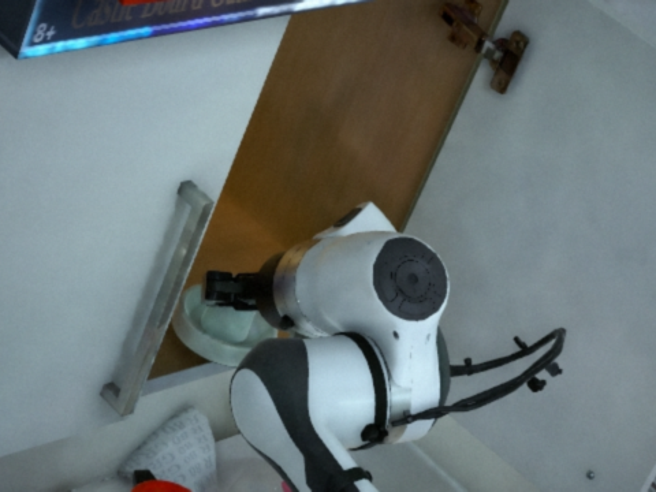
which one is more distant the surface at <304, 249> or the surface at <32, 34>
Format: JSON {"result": "surface at <304, 249>"}
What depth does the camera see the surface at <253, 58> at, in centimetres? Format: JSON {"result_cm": 192}
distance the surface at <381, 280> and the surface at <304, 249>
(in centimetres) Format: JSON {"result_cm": 15}
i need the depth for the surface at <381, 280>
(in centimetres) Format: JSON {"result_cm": 188}
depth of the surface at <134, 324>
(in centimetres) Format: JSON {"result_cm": 205}
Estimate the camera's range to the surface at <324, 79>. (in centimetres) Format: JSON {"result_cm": 235}
